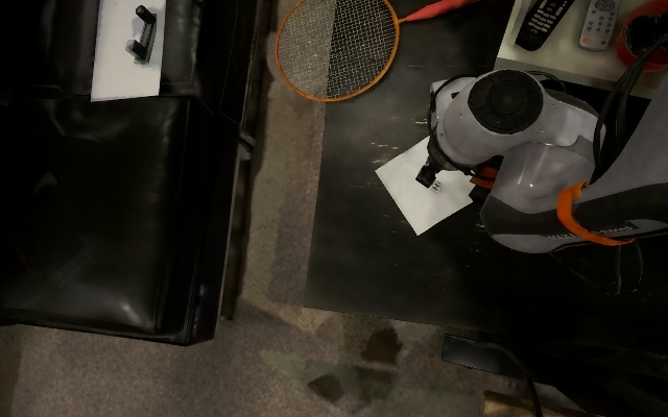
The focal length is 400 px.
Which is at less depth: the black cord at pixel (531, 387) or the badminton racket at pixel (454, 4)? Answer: The black cord
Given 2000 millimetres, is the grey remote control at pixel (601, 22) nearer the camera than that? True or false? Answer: True
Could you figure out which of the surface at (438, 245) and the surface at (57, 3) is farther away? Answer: The surface at (57, 3)
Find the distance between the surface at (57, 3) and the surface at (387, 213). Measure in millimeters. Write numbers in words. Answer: One thousand one hundred twelve millimetres
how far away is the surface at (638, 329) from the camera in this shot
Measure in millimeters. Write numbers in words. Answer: Seven hundred seven millimetres
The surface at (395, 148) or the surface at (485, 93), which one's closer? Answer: The surface at (485, 93)
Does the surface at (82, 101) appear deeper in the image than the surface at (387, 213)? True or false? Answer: True
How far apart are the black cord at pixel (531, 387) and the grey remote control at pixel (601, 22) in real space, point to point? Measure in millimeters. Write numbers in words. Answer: Six hundred thirty-six millimetres
